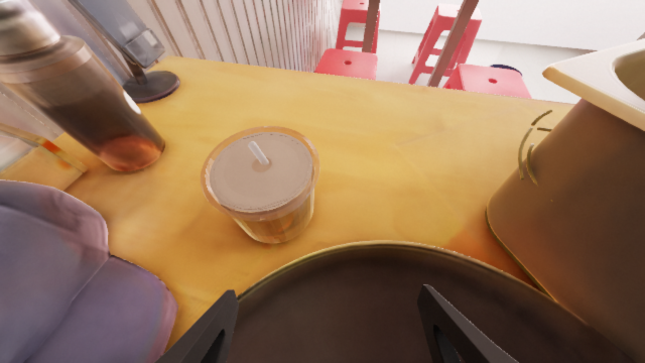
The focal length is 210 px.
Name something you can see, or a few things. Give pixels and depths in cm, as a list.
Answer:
- pump bottle (97, 115): 20.2 cm
- stool (449, 14): 141.4 cm
- plastic cup (259, 231): 17.8 cm

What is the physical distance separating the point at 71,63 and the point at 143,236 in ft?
0.53

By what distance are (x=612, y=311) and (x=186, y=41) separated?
0.72 meters

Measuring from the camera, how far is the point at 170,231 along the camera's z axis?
21.6 cm

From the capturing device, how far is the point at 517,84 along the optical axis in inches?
36.46

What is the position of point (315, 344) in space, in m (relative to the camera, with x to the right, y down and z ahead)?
(-0.005, 0.125, 0.161)

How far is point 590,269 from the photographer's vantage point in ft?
0.47

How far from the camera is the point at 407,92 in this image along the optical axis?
363 millimetres

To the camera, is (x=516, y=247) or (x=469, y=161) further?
(x=469, y=161)

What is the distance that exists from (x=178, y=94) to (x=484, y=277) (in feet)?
1.56

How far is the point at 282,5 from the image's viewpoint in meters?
0.91

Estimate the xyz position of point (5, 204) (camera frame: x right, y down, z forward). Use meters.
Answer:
(-0.241, 0.017, 0.160)

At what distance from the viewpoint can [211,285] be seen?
0.19 metres

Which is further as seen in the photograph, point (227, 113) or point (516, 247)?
point (227, 113)

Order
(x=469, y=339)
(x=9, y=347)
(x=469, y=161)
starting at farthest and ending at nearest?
(x=469, y=161)
(x=9, y=347)
(x=469, y=339)

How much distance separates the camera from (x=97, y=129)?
0.684 feet

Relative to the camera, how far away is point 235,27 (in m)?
0.62

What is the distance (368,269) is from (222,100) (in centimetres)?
33.5
